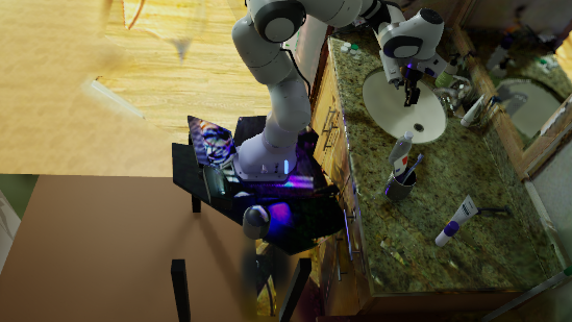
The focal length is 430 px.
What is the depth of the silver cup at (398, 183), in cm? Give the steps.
Physical size: about 8.2 cm
Endpoints: (387, 178), (411, 190)
Size in pixels = sqrt((411 - 387)^2 + (190 - 178)^2) = 27 px
Depth = focal length * physical size / size in pixels = 430 * 8.2 / 27 = 130.6 cm
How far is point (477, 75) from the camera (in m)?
1.77
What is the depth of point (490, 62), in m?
1.71
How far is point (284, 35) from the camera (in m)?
0.98
